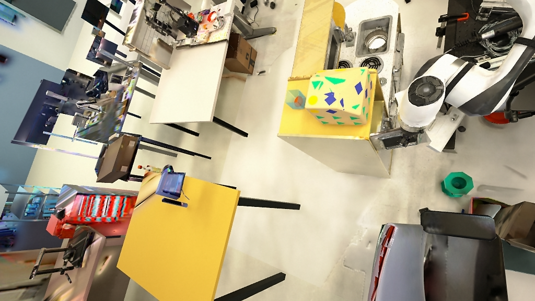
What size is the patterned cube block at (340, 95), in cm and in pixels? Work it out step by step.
Physical size ≈ 23.6 cm
Edges: (307, 94), (370, 96)
Size in the image = √((370 - 307)² + (96 - 94)²) = 63 px
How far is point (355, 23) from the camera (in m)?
1.511
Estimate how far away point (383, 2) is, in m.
1.447
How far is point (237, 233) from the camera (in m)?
2.257
